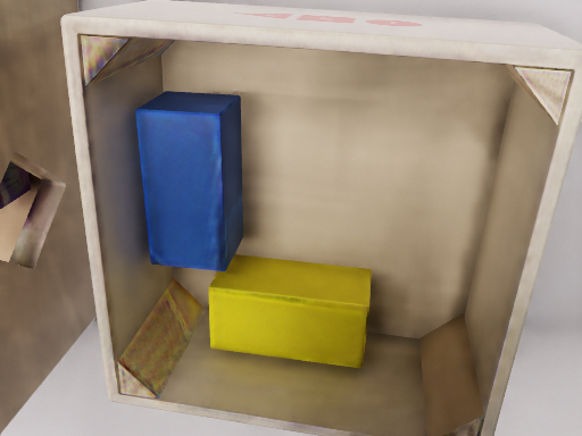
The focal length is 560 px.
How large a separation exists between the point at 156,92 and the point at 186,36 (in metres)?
0.064

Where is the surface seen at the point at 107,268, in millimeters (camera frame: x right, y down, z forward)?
(-58, 16, 177)

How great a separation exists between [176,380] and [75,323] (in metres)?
0.057

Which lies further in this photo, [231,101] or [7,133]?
[231,101]

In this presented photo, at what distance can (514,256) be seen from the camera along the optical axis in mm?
161

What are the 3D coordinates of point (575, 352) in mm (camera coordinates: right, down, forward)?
(117, 55, 230)

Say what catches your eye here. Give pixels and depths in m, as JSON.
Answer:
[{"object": "blue block", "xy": [172, 135], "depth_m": 0.182}, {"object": "yellow block", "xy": [279, 305], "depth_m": 0.205}]

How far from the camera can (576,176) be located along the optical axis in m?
0.200

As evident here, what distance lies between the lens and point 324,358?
212mm

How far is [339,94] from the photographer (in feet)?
0.644

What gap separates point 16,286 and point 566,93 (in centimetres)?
17.4

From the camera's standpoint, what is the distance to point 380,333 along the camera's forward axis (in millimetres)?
236

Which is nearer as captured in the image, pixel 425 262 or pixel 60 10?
pixel 60 10

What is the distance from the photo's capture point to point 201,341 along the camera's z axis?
8.87 inches

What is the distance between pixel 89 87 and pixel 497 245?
13.4cm

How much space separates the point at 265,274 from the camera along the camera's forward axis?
0.709 ft

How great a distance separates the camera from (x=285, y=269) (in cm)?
22.0
